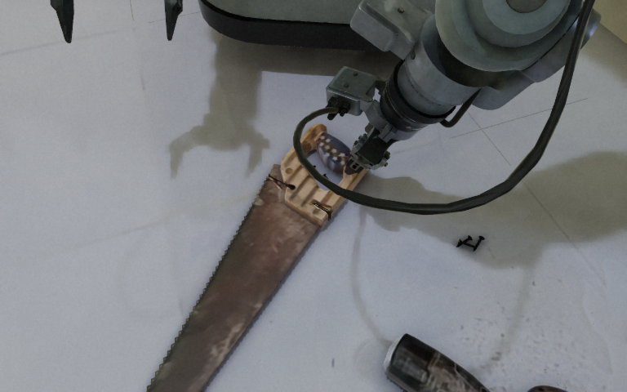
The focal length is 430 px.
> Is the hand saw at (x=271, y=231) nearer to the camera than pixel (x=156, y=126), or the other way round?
hand saw at (x=271, y=231)
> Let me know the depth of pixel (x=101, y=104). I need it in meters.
0.737
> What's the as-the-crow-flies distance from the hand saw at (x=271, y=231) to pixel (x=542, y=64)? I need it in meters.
0.373
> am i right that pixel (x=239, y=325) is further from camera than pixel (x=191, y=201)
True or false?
False.
